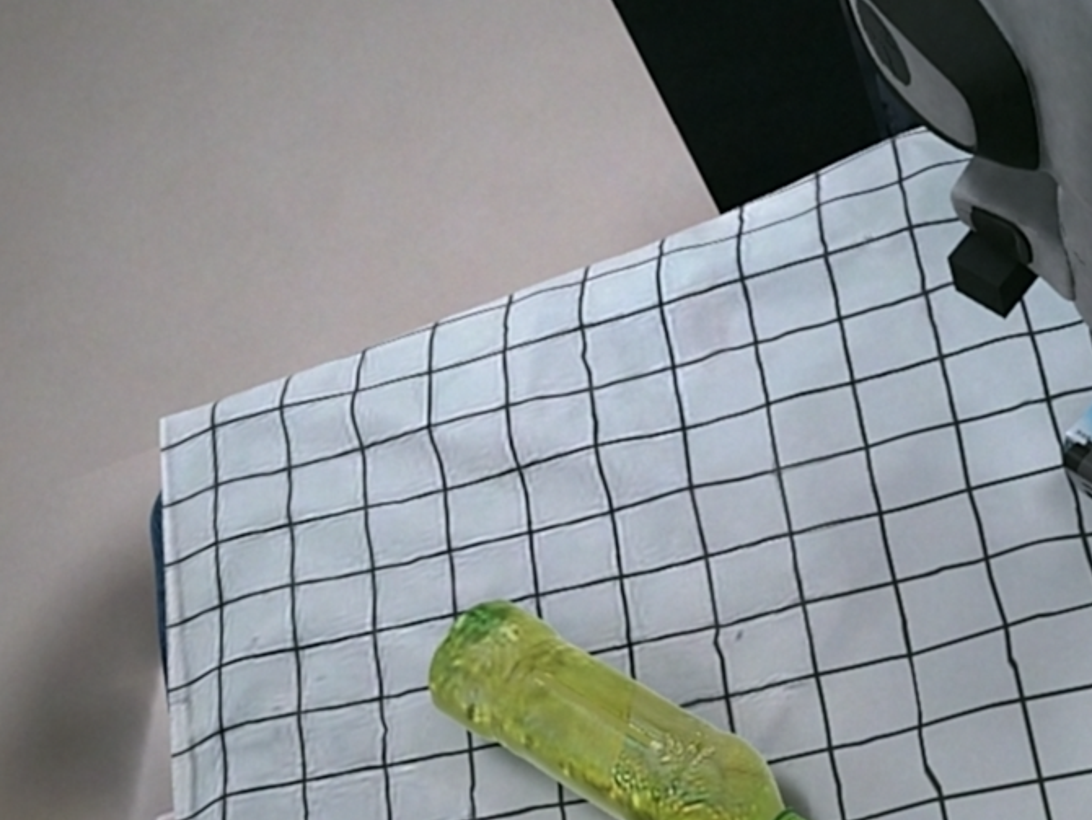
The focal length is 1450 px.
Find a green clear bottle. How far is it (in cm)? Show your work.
Position in the image: (726, 797)
Edges: (577, 793), (645, 686)
Apparent span = sqrt((645 - 577)^2 + (793 - 686)^2) = 127 px
Physical span ≈ 6.0 cm
Depth = focal length * physical span / apparent span = 1450 * 6.0 / 127 = 68.5 cm
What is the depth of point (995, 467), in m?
0.727
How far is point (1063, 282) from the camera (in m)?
0.520
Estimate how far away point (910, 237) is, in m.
0.772
